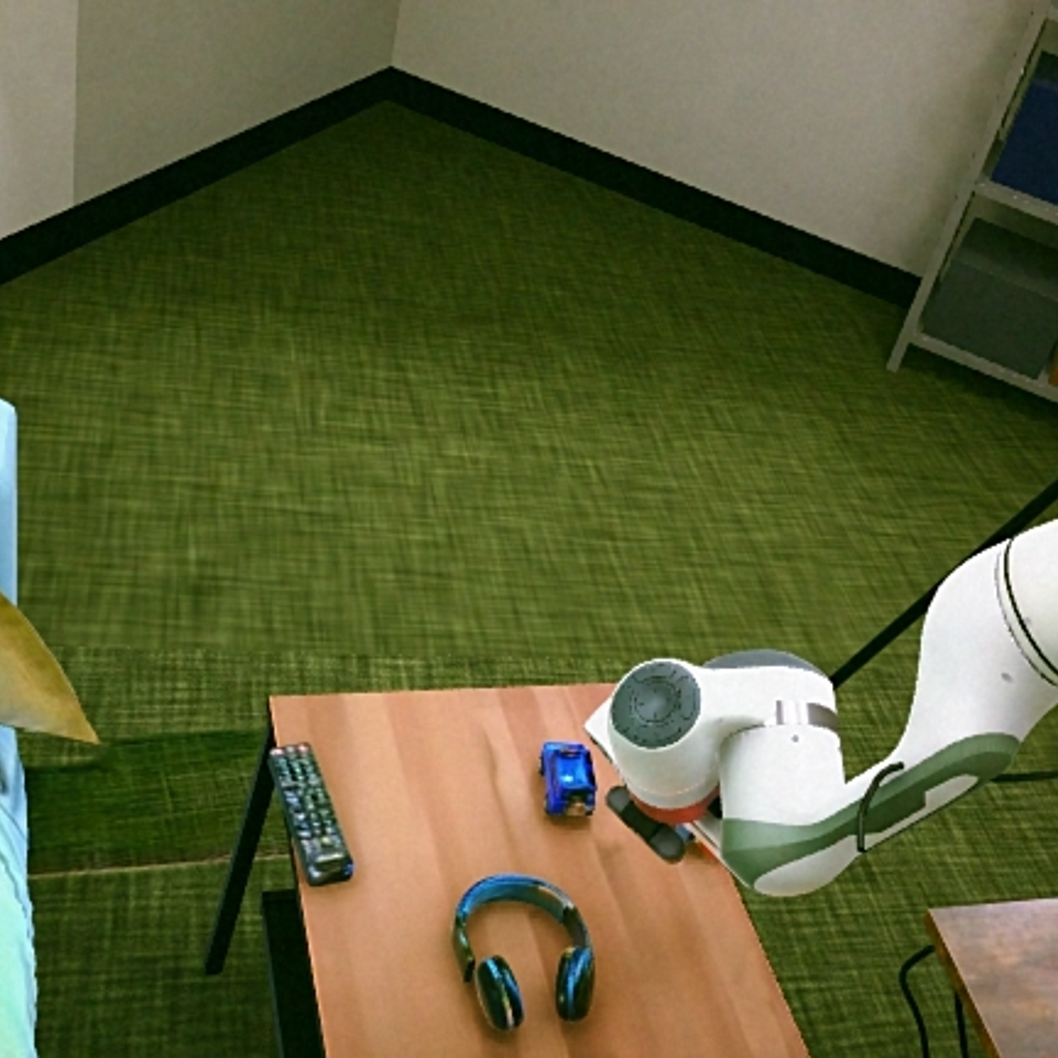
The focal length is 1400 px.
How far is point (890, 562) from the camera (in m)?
2.905
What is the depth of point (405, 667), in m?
2.280
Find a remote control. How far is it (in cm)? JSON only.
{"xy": [304, 777], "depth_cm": 141.9}
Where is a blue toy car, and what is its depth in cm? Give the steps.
Position in the image: (574, 765)
Edge pixels: (568, 742), (568, 817)
Size in the image = 817 - 742 = 75 px
Actual size ≈ 8.1 cm
Distance from the camera = focal length × actual size / size in the image = 1400 × 8.1 / 75 = 151.2 cm
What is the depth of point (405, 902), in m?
1.355
